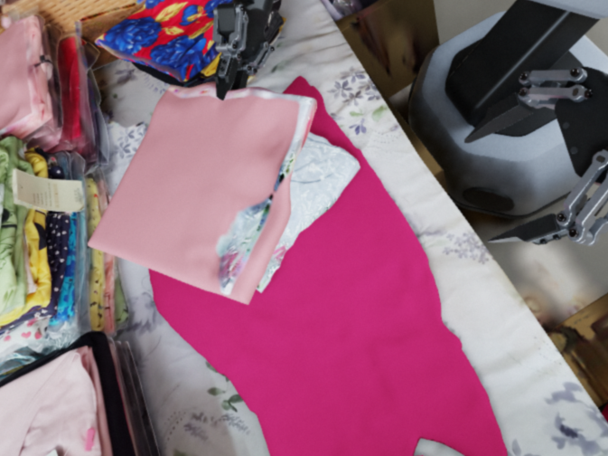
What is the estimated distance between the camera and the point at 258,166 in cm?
49.1

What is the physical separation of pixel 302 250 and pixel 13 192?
39.9 cm

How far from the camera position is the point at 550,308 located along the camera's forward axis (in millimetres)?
1193

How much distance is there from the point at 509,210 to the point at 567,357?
0.399 m

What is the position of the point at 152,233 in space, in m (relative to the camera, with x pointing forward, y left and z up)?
(0.516, 0.159, -0.002)

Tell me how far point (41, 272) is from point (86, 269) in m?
0.091

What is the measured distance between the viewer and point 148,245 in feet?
1.681

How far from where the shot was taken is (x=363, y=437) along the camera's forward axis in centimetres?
60.8

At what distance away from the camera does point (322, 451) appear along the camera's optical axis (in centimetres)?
62.0

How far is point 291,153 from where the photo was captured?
18.84 inches

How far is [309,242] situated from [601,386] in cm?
71.1

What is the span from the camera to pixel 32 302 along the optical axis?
25.40 inches

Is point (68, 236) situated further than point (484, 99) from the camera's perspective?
No

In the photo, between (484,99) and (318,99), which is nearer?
(318,99)

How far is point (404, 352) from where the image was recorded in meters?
0.615

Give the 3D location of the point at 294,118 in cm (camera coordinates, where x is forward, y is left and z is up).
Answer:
(48.8, 0.9, 12.0)

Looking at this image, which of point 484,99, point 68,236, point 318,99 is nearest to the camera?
point 68,236
